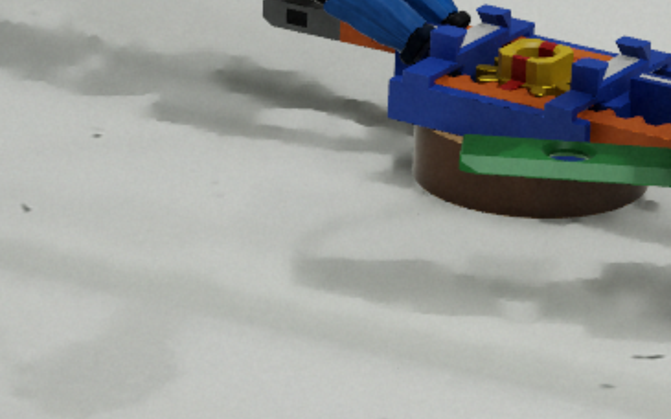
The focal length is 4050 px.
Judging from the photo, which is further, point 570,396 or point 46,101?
point 46,101

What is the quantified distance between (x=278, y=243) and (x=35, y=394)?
0.541 ft

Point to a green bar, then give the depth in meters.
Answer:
[609,162], 1.413 meters

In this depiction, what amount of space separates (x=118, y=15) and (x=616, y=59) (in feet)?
0.916

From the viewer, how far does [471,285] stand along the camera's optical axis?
4.811ft

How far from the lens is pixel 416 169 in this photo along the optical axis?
1.561 m

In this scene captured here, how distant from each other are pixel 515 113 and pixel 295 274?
0.371ft

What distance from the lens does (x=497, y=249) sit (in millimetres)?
1501

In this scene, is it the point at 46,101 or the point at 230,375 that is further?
the point at 46,101

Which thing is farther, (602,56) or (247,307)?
(602,56)

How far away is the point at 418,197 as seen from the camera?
60.95 inches

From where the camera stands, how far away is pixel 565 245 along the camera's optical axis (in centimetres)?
150.7

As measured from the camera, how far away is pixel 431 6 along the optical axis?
5.200 feet

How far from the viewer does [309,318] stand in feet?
4.699

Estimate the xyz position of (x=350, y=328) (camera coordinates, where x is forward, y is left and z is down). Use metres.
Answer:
(1.426, -0.005, 0.042)

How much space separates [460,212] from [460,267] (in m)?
0.056

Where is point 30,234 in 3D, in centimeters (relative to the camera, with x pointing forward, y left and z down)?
(149.8, 11.3, 0.9)

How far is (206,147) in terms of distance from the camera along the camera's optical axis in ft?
5.219
